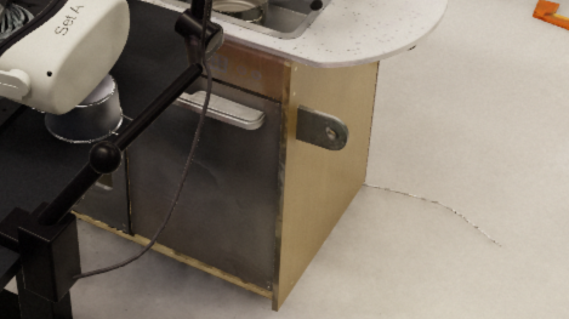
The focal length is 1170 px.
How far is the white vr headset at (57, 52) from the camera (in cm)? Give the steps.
Real size ≈ 11.1 cm
Endpoints: (28, 21), (92, 89)
Size in pixels = sqrt((92 - 28)^2 + (89 - 21)^2) = 93 px
Distance from the camera = focal length * real size / size in pixels = 1170 * 11.1 / 93 = 139.6 cm
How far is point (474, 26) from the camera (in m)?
2.759
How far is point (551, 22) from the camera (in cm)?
275.2
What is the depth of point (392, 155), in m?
2.407
